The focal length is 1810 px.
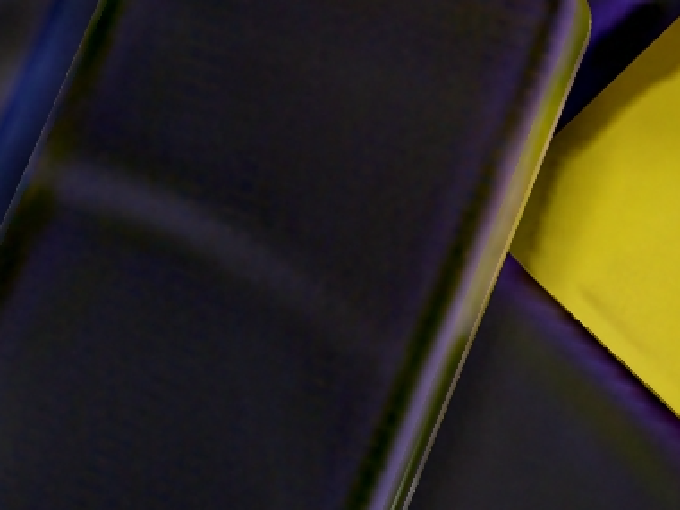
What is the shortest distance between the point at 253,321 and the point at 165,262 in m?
0.018

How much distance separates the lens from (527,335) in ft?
0.945

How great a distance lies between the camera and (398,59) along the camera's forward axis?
0.942 feet

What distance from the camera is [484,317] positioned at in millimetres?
290

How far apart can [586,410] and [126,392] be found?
72mm

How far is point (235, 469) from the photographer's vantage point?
10.70 inches

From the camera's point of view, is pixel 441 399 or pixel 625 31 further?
pixel 625 31

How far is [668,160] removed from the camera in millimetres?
285

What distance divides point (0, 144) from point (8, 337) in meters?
0.040

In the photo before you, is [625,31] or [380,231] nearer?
[380,231]

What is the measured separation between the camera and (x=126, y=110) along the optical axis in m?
0.294

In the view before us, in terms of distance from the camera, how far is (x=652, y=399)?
282mm

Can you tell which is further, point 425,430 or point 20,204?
point 20,204

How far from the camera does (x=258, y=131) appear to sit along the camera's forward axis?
288 mm

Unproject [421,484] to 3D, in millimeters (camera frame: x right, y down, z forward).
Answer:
(13, 36, 283)

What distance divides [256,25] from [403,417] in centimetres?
7.0

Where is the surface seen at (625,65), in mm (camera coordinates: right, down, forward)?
(47, -31, 299)

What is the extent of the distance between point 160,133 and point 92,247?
2.1cm

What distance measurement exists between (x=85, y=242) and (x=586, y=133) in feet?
0.270

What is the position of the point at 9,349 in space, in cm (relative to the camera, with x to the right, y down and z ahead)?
(-5.2, 1.5, 28.5)

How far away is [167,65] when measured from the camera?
11.61 inches
